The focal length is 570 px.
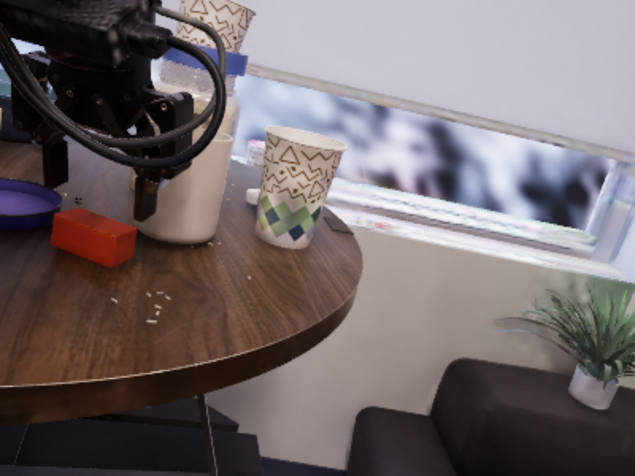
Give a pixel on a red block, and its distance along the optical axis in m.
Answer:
(88, 230), 0.442 m

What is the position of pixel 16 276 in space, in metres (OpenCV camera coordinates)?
(-0.215, 0.028, 0.396)

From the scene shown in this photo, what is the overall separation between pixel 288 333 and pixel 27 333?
0.174m

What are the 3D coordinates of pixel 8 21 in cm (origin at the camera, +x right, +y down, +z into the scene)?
(-16.3, -11.4, 28.5)

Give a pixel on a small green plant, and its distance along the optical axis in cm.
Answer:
[597,394], 144.3 cm

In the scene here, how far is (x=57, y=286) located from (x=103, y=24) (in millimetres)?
207

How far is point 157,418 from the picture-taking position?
3.082 feet

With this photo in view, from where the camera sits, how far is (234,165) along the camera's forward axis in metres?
0.892

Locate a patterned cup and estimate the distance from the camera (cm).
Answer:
[305,161], 55.3 cm

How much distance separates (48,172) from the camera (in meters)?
0.438

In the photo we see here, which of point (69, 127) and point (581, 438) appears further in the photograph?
point (581, 438)

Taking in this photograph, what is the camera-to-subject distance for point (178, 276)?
1.520 ft

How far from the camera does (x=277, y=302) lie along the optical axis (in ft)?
1.529

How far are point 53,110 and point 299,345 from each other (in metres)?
0.244

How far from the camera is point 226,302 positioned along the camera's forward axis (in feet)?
1.452

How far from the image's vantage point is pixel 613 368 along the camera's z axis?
4.651 ft

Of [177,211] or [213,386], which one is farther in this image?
[177,211]

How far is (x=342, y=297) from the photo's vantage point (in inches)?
20.03

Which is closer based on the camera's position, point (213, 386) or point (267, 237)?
point (213, 386)

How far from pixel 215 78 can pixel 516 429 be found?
1279 millimetres
